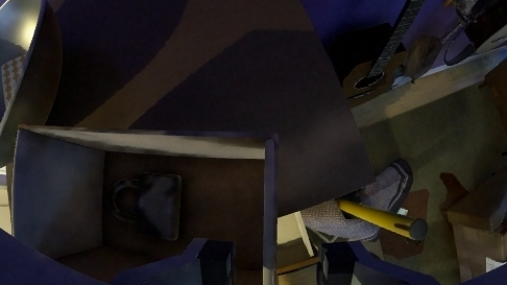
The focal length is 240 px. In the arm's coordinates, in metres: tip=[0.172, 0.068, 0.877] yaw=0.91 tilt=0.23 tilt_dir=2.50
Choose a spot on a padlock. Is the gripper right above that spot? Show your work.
Padlock: pixel (162, 203)
Going straight down, the gripper lands at: (276, 191)
Error right in the image ≈ -0.074 m
Error up in the image ≈ 0.012 m (as if seen from straight overhead; perspective puts the point's pixel below the landing spot)
Image right, in the arm's axes = (cos(yaw), sin(yaw)) = (cos(0.91), sin(0.91)) = (0.614, 0.790)
Image up, in the arm's axes = (-sin(yaw), cos(yaw)) = (-0.790, 0.614)
Move = error right * image right + error up * image up = -0.074 * (0.614, 0.790) + 0.012 * (-0.790, 0.614) = (-0.055, -0.051) m
Goal = tip + move = (0.172, 0.068) + (-0.055, -0.051) = (0.117, 0.017) m
Distance to move = sqrt((-0.055)^2 + (-0.051)^2) = 0.075 m
Lined up (within 0.02 m)? 0.075 >= 0.02, so no
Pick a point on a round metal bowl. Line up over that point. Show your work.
Round metal bowl: pixel (40, 72)
Going straight down, the gripper lands at: (276, 191)
Error right in the image ≈ -0.177 m
Error up in the image ≈ 0.091 m
Image right, in the arm's axes = (cos(yaw), sin(yaw)) = (cos(0.91), sin(0.91)) = (0.614, 0.790)
Image up, in the arm's axes = (-sin(yaw), cos(yaw)) = (-0.790, 0.614)
Move = error right * image right + error up * image up = -0.177 * (0.614, 0.790) + 0.091 * (-0.790, 0.614) = (-0.181, -0.084) m
Goal = tip + move = (0.172, 0.068) + (-0.181, -0.084) = (-0.009, -0.016) m
Distance to move = sqrt((-0.181)^2 + (-0.084)^2) = 0.200 m
Lined up before the move (within 0.02 m)? 0.200 >= 0.02, so no
